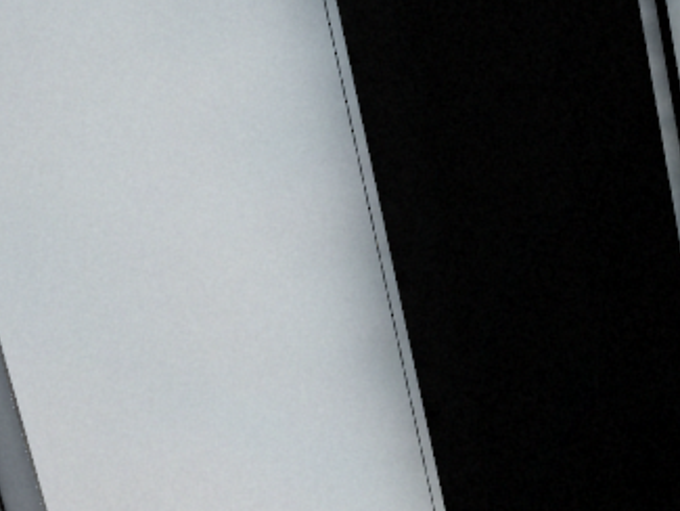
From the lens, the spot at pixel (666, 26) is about 2.7 metres away.
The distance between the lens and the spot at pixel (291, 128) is 2.7 metres.
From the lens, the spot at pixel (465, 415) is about 2.7 metres away.
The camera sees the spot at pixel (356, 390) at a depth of 2.8 metres.
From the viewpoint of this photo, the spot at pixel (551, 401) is 2.7 metres away.
